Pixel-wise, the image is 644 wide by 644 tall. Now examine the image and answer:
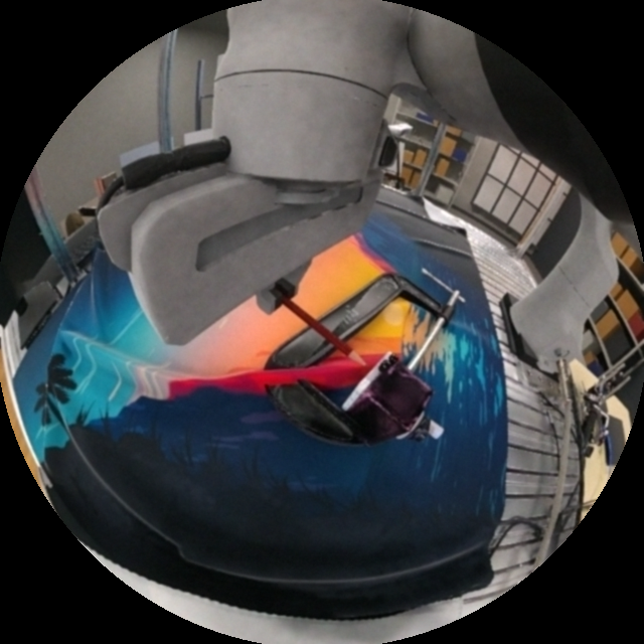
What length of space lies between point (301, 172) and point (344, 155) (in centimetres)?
2.0

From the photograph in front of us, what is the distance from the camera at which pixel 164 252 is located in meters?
0.065

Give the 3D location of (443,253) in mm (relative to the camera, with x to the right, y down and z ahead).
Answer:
(305, -174, 494)

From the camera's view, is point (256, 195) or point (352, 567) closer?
point (256, 195)

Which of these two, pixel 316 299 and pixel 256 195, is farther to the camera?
pixel 316 299

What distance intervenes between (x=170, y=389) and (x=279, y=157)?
22.0 cm

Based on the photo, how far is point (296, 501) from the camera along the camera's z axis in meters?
0.162

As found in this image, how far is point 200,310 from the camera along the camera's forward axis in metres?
0.100

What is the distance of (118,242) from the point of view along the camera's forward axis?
5.5cm

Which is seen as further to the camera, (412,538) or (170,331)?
(412,538)

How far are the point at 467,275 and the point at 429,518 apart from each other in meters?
0.497

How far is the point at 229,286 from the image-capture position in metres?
0.109

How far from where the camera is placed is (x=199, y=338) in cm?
24.8

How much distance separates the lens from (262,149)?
67mm

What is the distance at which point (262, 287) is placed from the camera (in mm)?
134

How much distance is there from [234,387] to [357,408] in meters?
0.114

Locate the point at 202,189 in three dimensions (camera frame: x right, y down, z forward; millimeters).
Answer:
(-45, -50, 67)
